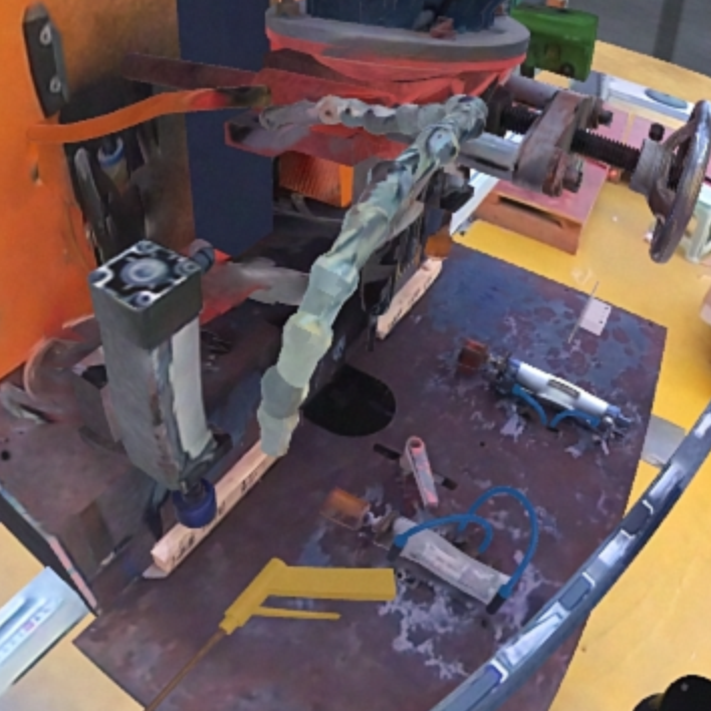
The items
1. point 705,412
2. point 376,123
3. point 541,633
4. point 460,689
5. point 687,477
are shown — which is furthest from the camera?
point 705,412

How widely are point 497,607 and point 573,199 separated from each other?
89.11 inches

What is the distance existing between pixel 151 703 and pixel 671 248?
1.610 ft

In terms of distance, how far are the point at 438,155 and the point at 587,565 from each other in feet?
1.350

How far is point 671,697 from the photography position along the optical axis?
74.8cm

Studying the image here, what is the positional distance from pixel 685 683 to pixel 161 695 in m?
0.832

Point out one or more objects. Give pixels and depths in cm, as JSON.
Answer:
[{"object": "long profile bar", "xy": [472, 701], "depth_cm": 39.4}, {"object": "yellow air blow gun", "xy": [286, 577], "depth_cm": 48.3}, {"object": "metal handwheel", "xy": [661, 250], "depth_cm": 33.4}]

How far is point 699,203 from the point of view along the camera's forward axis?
229.1 cm

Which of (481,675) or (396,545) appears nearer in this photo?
(481,675)

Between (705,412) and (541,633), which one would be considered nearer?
(541,633)

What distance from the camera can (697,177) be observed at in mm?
294

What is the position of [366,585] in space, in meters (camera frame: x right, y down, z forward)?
(0.013, 0.199, 0.485)

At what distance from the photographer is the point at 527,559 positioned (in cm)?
45.1

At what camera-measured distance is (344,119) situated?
0.314 metres

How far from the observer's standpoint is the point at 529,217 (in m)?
2.376

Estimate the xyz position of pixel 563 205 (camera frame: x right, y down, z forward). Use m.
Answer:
(0.890, -0.612, 2.331)

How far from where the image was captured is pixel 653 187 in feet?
1.108

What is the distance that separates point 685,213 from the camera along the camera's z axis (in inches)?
12.01
